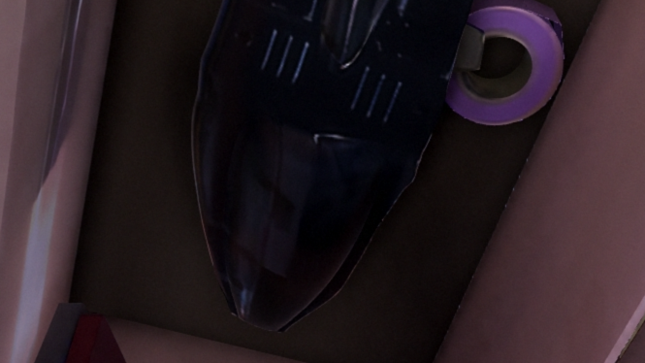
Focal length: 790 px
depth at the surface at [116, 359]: 4.8 inches
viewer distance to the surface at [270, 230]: 11.1 inches
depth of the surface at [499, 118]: 10.9 inches
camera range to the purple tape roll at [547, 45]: 10.2 inches
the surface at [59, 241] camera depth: 12.1 inches
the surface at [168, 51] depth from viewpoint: 11.5 inches
